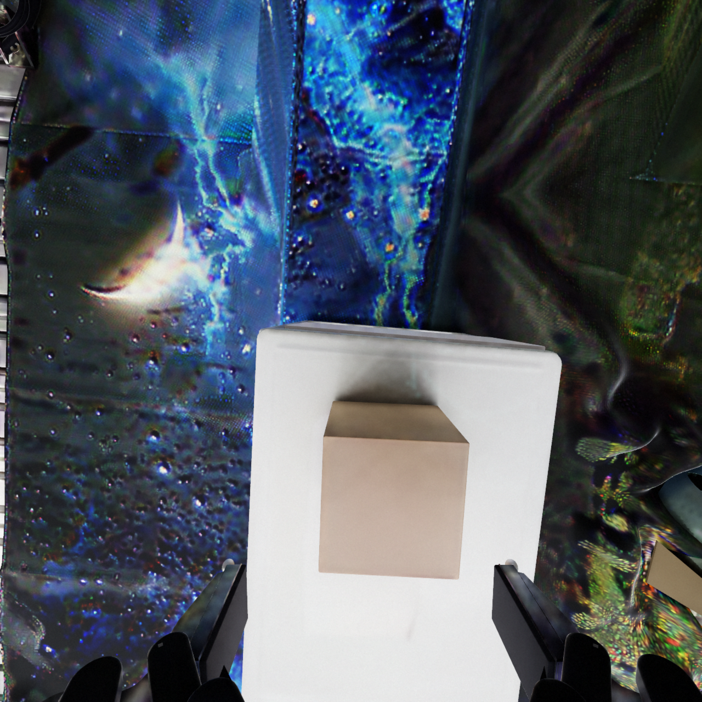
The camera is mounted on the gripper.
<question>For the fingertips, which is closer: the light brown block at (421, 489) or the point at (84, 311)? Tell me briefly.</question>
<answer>the light brown block at (421, 489)</answer>
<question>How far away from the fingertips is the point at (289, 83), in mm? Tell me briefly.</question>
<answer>Approximately 423 mm.</answer>
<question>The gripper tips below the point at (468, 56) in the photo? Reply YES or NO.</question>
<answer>YES.</answer>
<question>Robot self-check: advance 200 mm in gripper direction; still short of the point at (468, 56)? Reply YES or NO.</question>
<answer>YES</answer>
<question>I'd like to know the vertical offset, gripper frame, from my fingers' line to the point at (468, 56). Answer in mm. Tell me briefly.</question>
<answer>About 342 mm up.</answer>
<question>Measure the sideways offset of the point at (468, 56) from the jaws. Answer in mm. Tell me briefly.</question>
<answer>109 mm right, roughly.</answer>
